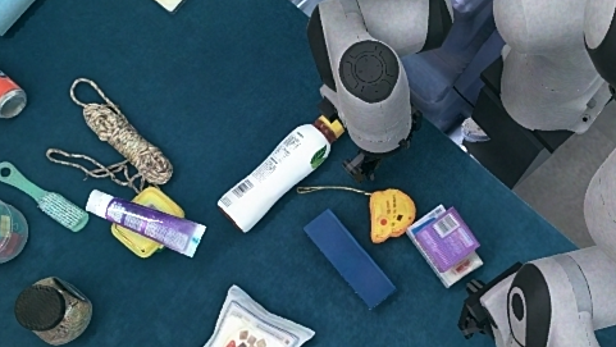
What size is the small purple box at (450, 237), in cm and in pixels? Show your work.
Actual size ≈ 7.1 cm
Edge pixels: (427, 254), (467, 225)
Size in pixels = √((467 − 427)² + (254 − 225)²) = 49 px
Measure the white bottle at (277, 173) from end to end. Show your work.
Actual size ≈ 20.2 cm
Edge pixels: (230, 218), (328, 126)
Size in pixels = √((328 − 230)² + (218 − 126)²) = 134 px
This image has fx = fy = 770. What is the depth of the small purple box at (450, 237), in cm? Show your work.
Distance = focal length × actual size / size in pixels = 770 × 7.1 / 49 = 111.6 cm
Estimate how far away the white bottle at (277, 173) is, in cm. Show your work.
Distance = focal length × actual size / size in pixels = 770 × 20.2 / 134 = 116.1 cm
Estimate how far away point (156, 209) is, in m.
1.125
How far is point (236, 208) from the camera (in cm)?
114.0
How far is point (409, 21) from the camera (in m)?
0.932
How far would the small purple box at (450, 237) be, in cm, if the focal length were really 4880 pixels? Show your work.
Distance = focal length × actual size / size in pixels = 4880 × 7.1 / 49 = 707.1 cm
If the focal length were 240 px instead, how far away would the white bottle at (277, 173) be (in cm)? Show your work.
Distance = focal length × actual size / size in pixels = 240 × 20.2 / 134 = 36.2 cm
